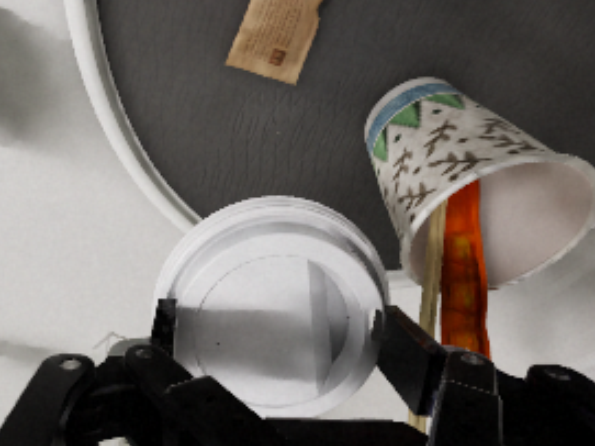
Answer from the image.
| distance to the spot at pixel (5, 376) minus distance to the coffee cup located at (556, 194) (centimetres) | 19.8 |
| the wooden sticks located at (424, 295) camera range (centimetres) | 25.1 |
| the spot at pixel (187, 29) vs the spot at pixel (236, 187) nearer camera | spot at pixel (187, 29) |
